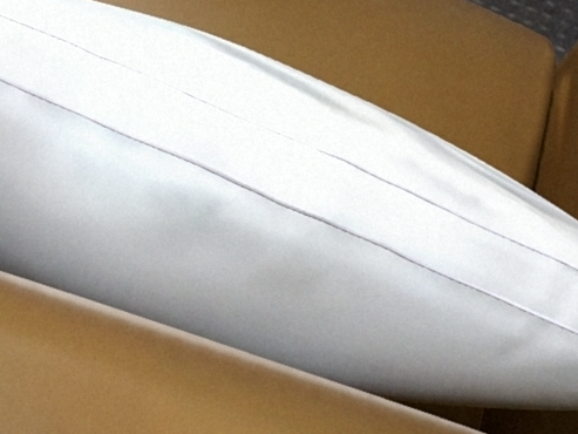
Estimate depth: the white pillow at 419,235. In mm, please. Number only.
771
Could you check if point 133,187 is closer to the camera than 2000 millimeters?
yes
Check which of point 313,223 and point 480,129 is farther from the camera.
point 480,129
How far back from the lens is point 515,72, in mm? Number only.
1284
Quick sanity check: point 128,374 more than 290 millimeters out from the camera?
yes
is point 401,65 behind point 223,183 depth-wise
yes
